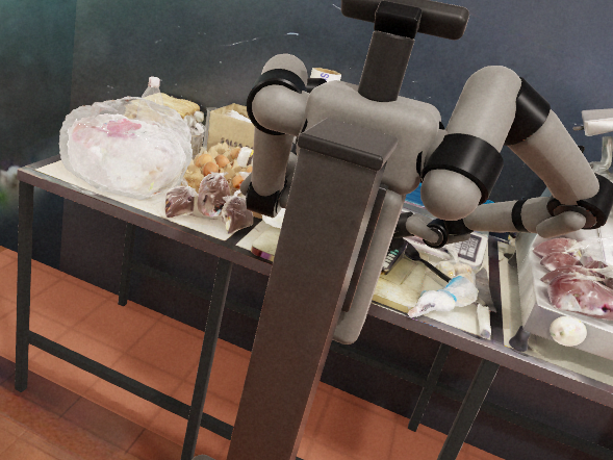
Prompt: what is distance between the meat bag at pixel column 578, row 287 and the spot at pixel column 511, row 23
Reply in plain English.
Response: A straight line from the meat bag at pixel column 578, row 287 to the spot at pixel column 511, row 23 would be 0.80 metres long.

Prompt: Tell me which of the large clear bag at pixel column 110, row 161 and the spot at pixel column 511, row 23 is more distant from the lens. Reply in plain English.
Response: Of the two, the large clear bag at pixel column 110, row 161 and the spot at pixel column 511, row 23, the farther is the spot at pixel column 511, row 23.

Prompt: what is distance of the spot at pixel column 441, row 24 to the camera
Reply in plain English.
Response: The camera depth at the spot at pixel column 441, row 24 is 0.76 metres.

Prompt: Am I right that the spot at pixel column 402, row 64 is closer to the camera than the spot at pixel column 227, row 248, or not?
Response: Yes

